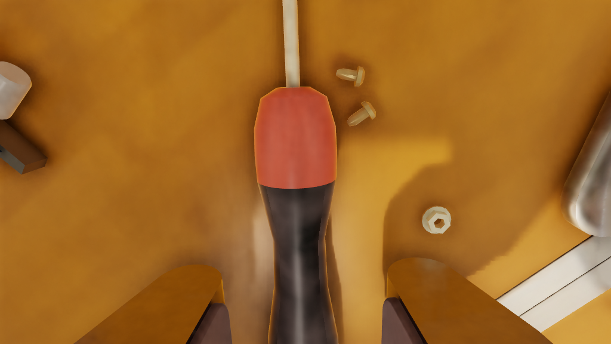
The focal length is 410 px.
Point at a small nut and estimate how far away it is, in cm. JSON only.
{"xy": [430, 212], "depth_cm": 14.6}
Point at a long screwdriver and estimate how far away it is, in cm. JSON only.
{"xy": [302, 286], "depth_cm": 12.8}
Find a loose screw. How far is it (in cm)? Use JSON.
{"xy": [345, 72], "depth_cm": 13.2}
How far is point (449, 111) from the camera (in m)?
0.14
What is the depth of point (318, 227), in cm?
12.5
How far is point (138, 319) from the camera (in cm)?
10.9
